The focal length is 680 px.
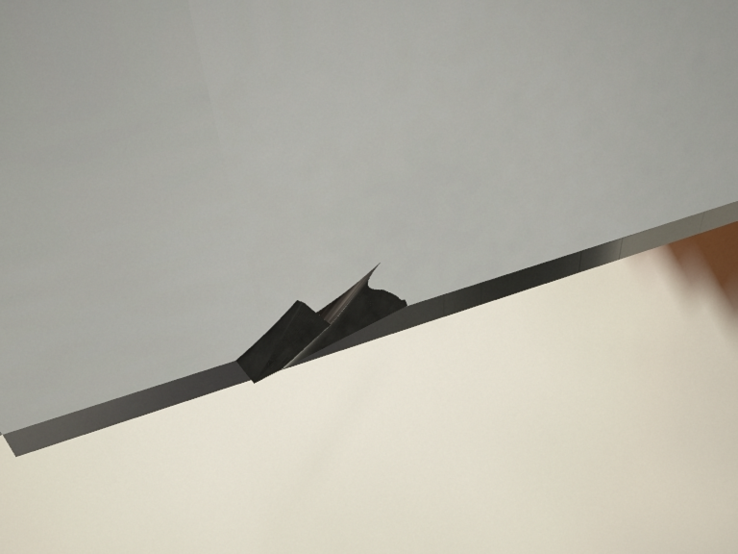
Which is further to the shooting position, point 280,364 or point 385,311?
point 385,311

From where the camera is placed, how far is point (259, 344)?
2.107 metres

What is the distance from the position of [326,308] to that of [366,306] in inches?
5.29

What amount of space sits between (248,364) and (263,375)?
0.248 ft

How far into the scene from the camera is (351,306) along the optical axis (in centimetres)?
215.7

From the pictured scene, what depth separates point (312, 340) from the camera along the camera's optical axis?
2.070 metres

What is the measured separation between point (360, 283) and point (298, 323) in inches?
9.21

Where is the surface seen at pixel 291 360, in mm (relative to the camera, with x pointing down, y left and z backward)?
(252, 235, -2078)

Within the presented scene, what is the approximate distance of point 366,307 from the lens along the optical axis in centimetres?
219.1

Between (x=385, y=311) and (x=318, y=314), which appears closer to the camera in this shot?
(x=318, y=314)

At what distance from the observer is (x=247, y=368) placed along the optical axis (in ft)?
6.851

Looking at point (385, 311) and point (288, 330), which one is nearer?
point (288, 330)

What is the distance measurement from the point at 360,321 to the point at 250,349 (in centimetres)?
35.9

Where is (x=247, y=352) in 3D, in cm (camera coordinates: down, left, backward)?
(23.4, 37.7, -212.3)

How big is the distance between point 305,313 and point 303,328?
0.047 m

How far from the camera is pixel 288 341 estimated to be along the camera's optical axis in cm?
205.2

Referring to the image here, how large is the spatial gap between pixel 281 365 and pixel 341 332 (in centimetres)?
22.4

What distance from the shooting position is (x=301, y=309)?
6.745 ft

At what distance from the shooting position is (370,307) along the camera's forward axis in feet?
7.212

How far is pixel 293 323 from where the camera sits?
6.738 ft

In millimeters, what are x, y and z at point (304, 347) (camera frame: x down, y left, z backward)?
(214, 196, -2071)
